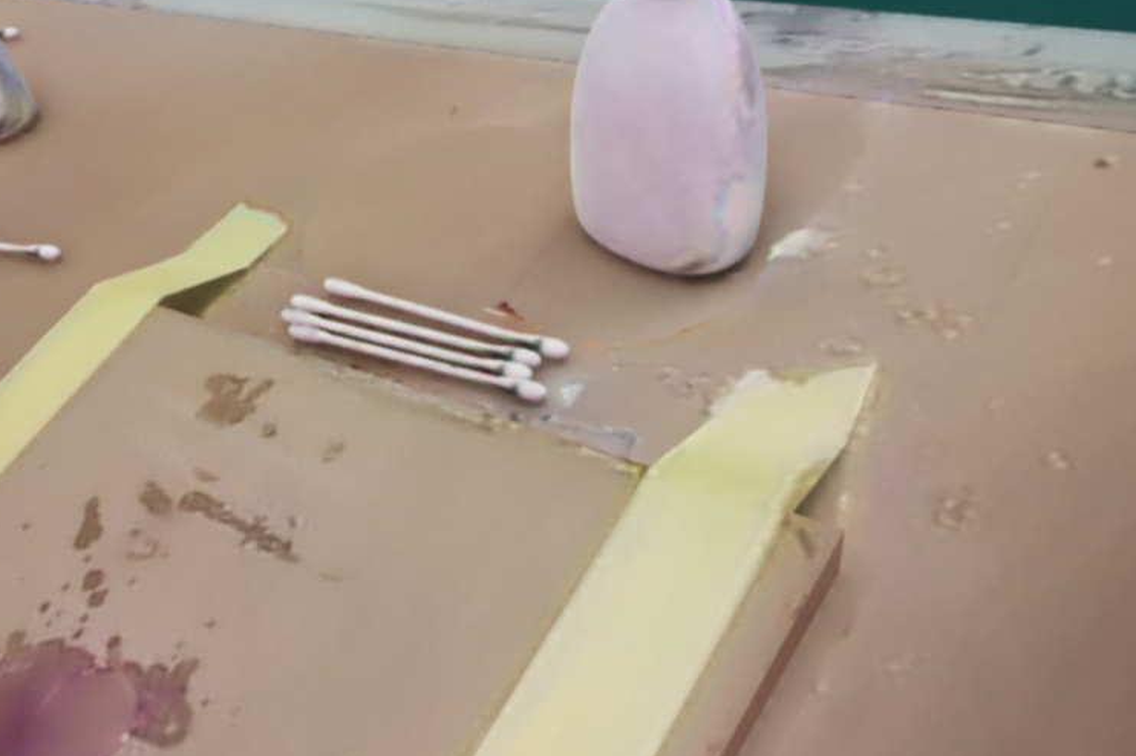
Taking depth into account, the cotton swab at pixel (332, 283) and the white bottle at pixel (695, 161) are 9 cm apart.
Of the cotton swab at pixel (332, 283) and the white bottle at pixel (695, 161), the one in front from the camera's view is the white bottle.
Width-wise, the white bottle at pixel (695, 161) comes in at 4 cm.
